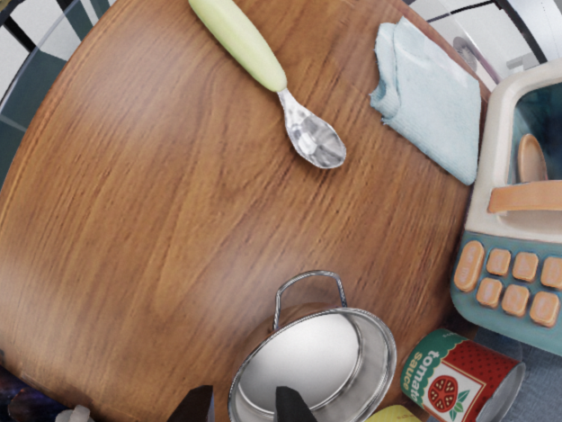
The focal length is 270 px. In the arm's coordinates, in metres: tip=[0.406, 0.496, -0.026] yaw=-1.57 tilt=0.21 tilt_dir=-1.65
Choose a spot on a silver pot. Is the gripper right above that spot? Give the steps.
Silver pot: at (281, 351)
Going straight down, the gripper lands at: (236, 378)
Error right in the image ≈ 0.027 m
Error up in the image ≈ 0.016 m
Image right, in the arm's axes = (cos(yaw), sin(yaw)) = (cos(-1.57), sin(-1.57)) = (0.001, -1.000)
Image up, in the arm's axes = (-sin(yaw), cos(yaw)) = (1.000, 0.001)
Move = error right * image right + error up * image up = 0.027 * (0.001, -1.000) + 0.016 * (1.000, 0.001) = (0.016, -0.027) m
Goal = tip + move = (0.406, 0.496) + (0.016, -0.027) = (0.422, 0.469) m
Length of the move = sqrt(0.016^2 + (-0.027)^2) = 0.031 m
Lined up (within 0.02 m)? 0.031 >= 0.02, so no
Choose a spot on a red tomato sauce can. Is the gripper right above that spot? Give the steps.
Red tomato sauce can: at (432, 365)
Going straight down, the gripper lands at: (236, 378)
Error right in the image ≈ 0.136 m
Error up in the image ≈ -0.012 m (as if seen from straight overhead; perspective puts the point's pixel above the landing spot)
Image right, in the arm's axes = (cos(yaw), sin(yaw)) = (cos(-1.57), sin(-1.57)) = (0.001, -1.000)
Image up, in the arm's axes = (-sin(yaw), cos(yaw)) = (1.000, 0.001)
Move = error right * image right + error up * image up = 0.136 * (0.001, -1.000) + (-0.012) * (1.000, 0.001) = (-0.012, -0.136) m
Goal = tip + move = (0.406, 0.496) + (-0.012, -0.136) = (0.394, 0.360) m
Length of the move = sqrt((-0.012)^2 + (-0.136)^2) = 0.137 m
Lined up (within 0.02 m)? 0.137 >= 0.02, so no
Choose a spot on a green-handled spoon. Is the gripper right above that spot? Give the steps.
Green-handled spoon: at (261, 58)
Going straight down, the gripper lands at: (236, 378)
Error right in the image ≈ 0.011 m
Error up in the image ≈ 0.179 m
Image right, in the arm's axes = (cos(yaw), sin(yaw)) = (cos(-1.57), sin(-1.57)) = (0.001, -1.000)
Image up, in the arm's axes = (-sin(yaw), cos(yaw)) = (1.000, 0.001)
Move = error right * image right + error up * image up = 0.011 * (0.001, -1.000) + 0.179 * (1.000, 0.001) = (0.179, -0.011) m
Goal = tip + move = (0.406, 0.496) + (0.179, -0.011) = (0.585, 0.485) m
Length of the move = sqrt(0.179^2 + (-0.011)^2) = 0.179 m
Lined up (within 0.02 m)? 0.179 >= 0.02, so no
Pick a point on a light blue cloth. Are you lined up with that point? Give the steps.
Light blue cloth: at (441, 116)
Going straight down, the gripper lands at: (236, 378)
Error right in the image ≈ 0.153 m
Error up in the image ≈ 0.169 m
Image right, in the arm's axes = (cos(yaw), sin(yaw)) = (cos(-1.57), sin(-1.57)) = (0.001, -1.000)
Image up, in the arm's axes = (-sin(yaw), cos(yaw)) = (1.000, 0.001)
Move = error right * image right + error up * image up = 0.153 * (0.001, -1.000) + 0.169 * (1.000, 0.001) = (0.169, -0.153) m
Goal = tip + move = (0.406, 0.496) + (0.169, -0.153) = (0.575, 0.343) m
Length of the move = sqrt(0.169^2 + (-0.153)^2) = 0.228 m
Lined up (within 0.02 m)? 0.228 >= 0.02, so no
